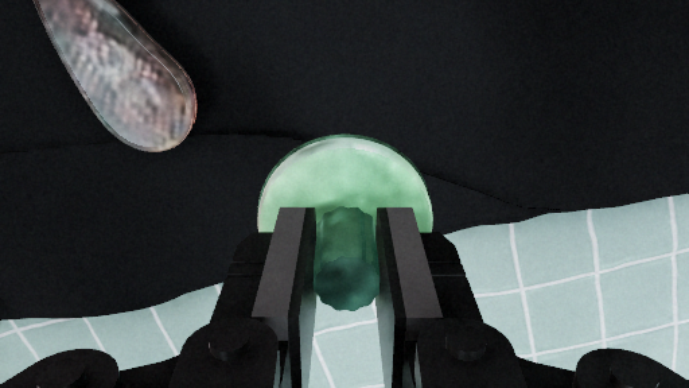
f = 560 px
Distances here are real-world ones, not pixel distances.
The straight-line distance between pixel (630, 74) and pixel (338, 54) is 123 mm.
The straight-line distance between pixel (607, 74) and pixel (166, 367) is 224 mm.
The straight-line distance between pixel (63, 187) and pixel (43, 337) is 100 mm.
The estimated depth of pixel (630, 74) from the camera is 238 mm.
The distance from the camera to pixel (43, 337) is 308 mm.
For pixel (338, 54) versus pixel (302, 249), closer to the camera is pixel (302, 249).
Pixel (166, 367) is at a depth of 74 mm.
